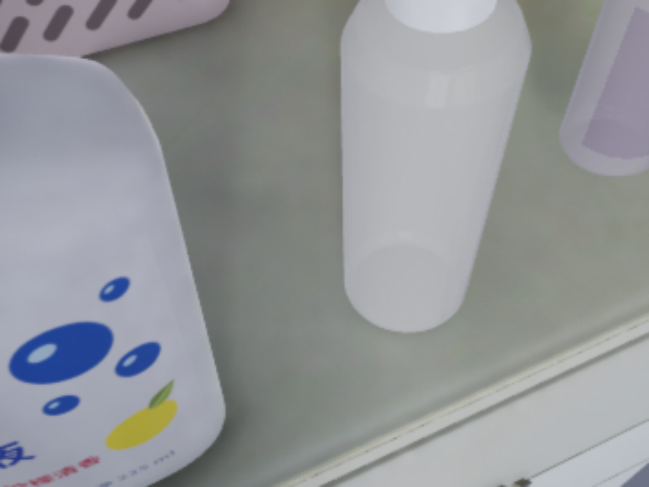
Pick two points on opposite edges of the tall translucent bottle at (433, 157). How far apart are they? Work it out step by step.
True span ≈ 4.3 cm
Opposite edges: (342, 152), (502, 162)
Span in pixels = sqrt((502 - 342)^2 + (162 - 152)^2) = 160 px
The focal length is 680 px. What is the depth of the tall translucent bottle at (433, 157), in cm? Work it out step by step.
Distance from the camera = focal length * true span / span in pixels = 680 * 4.3 / 160 = 18.3 cm
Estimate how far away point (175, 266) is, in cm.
14.8
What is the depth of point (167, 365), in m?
0.167
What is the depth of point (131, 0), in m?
0.320
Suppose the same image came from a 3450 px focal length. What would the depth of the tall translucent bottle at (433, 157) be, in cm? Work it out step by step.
Distance from the camera = focal length * true span / span in pixels = 3450 * 4.3 / 160 = 92.7 cm
